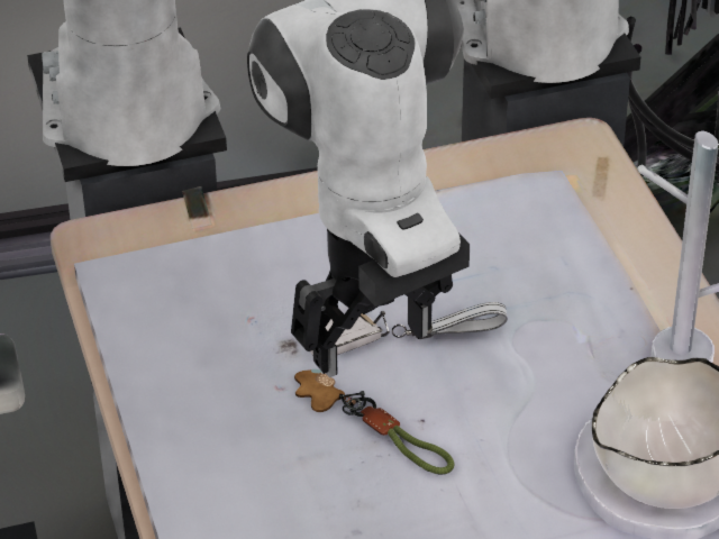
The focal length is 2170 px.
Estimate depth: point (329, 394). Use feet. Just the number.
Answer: 6.5
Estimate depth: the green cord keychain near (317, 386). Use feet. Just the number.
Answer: 6.5
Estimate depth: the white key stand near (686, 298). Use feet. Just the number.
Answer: 6.4
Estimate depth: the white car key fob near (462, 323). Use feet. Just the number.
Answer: 6.7
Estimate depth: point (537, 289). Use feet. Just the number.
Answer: 6.8
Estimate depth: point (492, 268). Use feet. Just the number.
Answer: 6.9
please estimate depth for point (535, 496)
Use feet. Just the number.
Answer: 6.2
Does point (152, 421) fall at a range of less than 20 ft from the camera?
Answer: Yes
